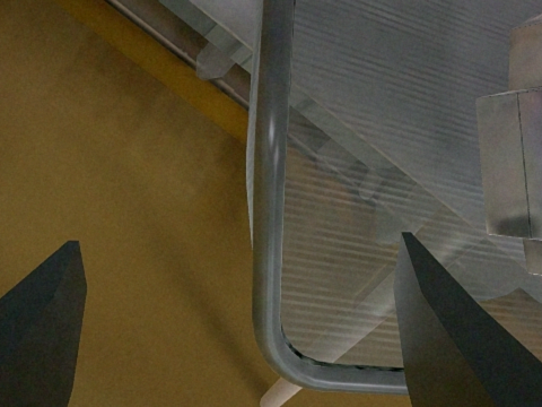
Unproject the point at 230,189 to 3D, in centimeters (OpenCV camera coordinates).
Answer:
(-5.7, -2.0, 100.5)

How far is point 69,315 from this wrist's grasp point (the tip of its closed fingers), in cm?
2.6

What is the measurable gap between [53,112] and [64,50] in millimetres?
87

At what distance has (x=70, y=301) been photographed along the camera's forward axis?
0.100m

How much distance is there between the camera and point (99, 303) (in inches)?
34.84

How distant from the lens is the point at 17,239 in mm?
850

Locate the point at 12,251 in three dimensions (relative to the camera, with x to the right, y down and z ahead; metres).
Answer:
(-0.309, 0.058, 0.845)

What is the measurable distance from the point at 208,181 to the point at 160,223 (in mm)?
94

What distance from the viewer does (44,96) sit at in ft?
2.943

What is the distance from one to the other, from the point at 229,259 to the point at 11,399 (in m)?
0.904

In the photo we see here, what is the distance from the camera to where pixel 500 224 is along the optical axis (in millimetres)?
175

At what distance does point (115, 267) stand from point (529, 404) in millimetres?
861

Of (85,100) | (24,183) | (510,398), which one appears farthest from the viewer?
(85,100)

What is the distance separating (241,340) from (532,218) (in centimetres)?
83.1

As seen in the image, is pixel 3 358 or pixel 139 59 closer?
pixel 3 358

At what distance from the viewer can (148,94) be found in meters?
0.968

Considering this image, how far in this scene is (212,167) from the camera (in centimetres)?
99.7

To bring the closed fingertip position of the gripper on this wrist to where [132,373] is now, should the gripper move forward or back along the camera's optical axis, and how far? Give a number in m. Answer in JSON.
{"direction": "forward", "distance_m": 0.780}

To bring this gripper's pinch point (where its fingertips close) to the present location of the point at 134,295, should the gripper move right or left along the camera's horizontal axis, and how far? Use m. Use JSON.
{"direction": "left", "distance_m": 0.170}

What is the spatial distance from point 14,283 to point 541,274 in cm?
76.2

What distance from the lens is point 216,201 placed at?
990 mm

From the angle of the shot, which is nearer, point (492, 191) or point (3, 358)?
point (3, 358)

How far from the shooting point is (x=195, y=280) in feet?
3.129

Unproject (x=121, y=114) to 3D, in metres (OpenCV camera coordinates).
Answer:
(-0.200, -0.118, 0.944)

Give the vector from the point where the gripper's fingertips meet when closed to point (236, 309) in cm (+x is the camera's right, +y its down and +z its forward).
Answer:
(-4.2, 13.4, 86.6)

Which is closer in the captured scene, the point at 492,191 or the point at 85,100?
the point at 492,191

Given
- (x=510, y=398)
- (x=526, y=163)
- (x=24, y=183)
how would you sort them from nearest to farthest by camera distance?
(x=510, y=398) → (x=526, y=163) → (x=24, y=183)
